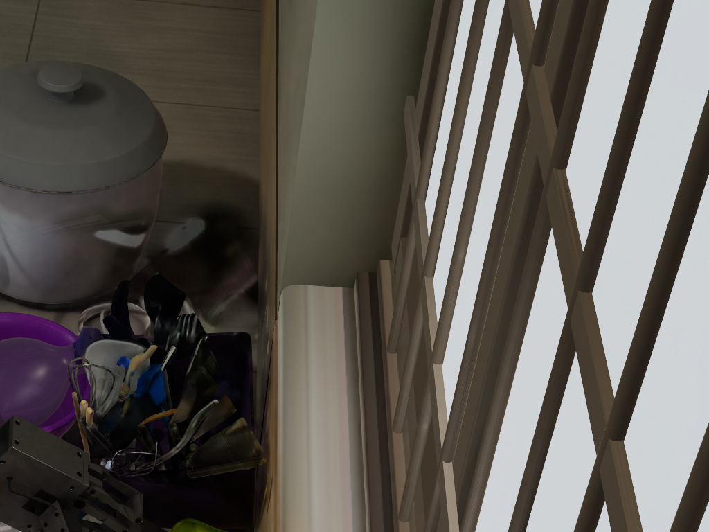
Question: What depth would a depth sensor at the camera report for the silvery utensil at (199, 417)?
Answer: approximately 1.53 meters

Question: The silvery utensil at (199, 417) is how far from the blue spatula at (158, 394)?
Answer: approximately 0.05 meters

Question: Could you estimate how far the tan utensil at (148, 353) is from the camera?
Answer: approximately 1.56 meters

